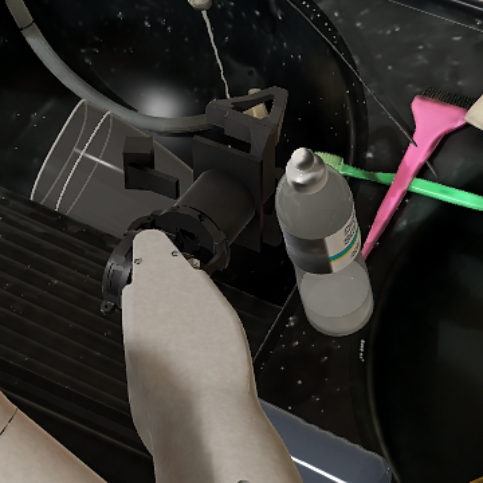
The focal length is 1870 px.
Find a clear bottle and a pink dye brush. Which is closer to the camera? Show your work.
Clear bottle: pixel (317, 238), depth ≈ 154.0 cm
Pink dye brush: pixel (452, 108), depth ≈ 178.6 cm
Comparison: 154.0 < 178.6
Answer: clear bottle
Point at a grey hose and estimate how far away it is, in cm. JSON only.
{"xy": [164, 122], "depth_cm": 200.7}
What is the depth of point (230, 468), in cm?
131.0
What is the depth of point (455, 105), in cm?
178.8
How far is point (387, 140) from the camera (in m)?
1.793
